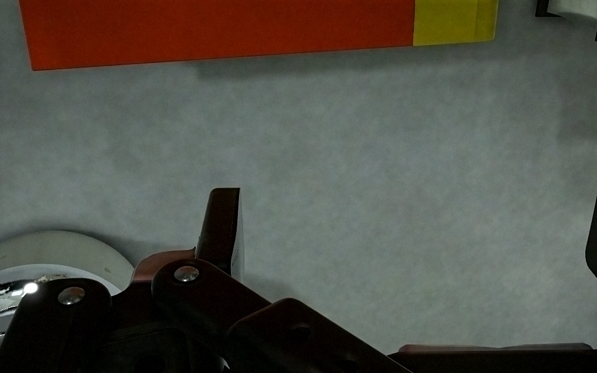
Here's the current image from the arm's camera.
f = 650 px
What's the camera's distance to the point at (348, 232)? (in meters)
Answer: Around 0.305 meters.
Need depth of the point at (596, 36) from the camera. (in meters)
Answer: Around 0.242 meters.
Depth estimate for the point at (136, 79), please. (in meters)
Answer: Around 0.258 meters.
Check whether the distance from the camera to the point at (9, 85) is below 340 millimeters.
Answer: Yes.
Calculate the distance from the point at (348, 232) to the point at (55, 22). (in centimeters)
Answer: Around 16.0 centimeters.
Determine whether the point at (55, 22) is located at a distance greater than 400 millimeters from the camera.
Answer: No.
